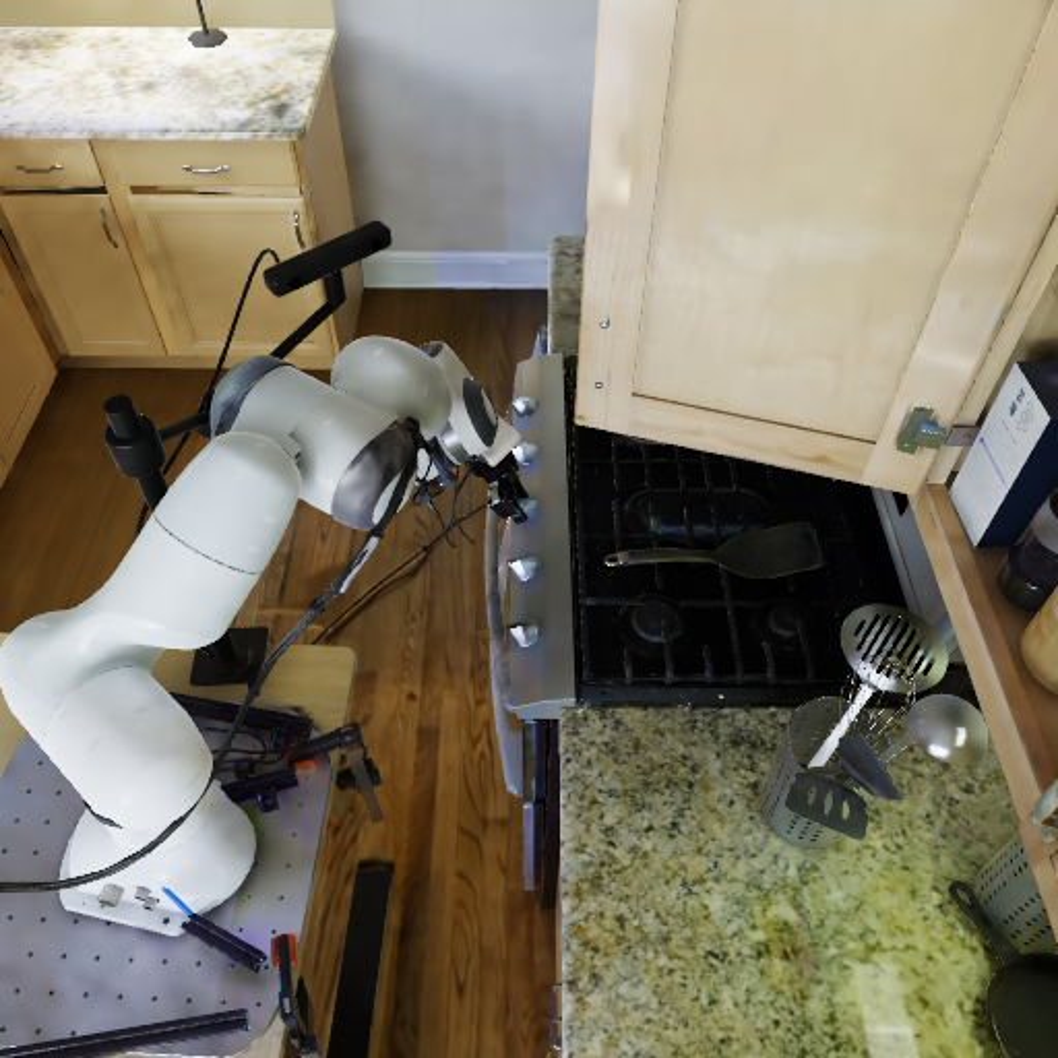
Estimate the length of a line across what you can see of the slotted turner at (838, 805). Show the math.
Physical span: about 8.6 cm
Opposite edges: (790, 785), (867, 817)
Span in pixels = sqrt((867 - 790)^2 + (817 - 785)^2) = 83 px
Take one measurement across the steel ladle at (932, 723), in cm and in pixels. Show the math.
Physical span: about 7.1 cm
Opposite edges: (932, 694), (932, 755)
Span in pixels = 755 - 694 = 61 px
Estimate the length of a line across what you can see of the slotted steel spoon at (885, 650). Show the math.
Physical span: about 10.9 cm
Opposite edges: (866, 605), (902, 691)
Span in pixels = sqrt((902 - 866)^2 + (691 - 605)^2) = 93 px
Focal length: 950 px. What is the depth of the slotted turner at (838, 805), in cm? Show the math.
Distance from the camera = focal length * physical span / span in pixels = 950 * 8.6 / 83 = 98.4 cm
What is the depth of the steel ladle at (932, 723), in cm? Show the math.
Distance from the camera = focal length * physical span / span in pixels = 950 * 7.1 / 61 = 110.6 cm
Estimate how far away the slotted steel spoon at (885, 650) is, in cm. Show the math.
Distance from the camera = focal length * physical span / span in pixels = 950 * 10.9 / 93 = 111.3 cm
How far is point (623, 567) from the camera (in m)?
1.54
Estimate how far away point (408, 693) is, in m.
2.41
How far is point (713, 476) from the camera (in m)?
1.68
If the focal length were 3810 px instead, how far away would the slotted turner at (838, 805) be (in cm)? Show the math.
Distance from the camera = focal length * physical span / span in pixels = 3810 * 8.6 / 83 = 394.8 cm
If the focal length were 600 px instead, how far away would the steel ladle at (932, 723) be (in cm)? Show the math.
Distance from the camera = focal length * physical span / span in pixels = 600 * 7.1 / 61 = 69.8 cm
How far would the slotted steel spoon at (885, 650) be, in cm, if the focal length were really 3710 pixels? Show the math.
Distance from the camera = focal length * physical span / span in pixels = 3710 * 10.9 / 93 = 434.8 cm
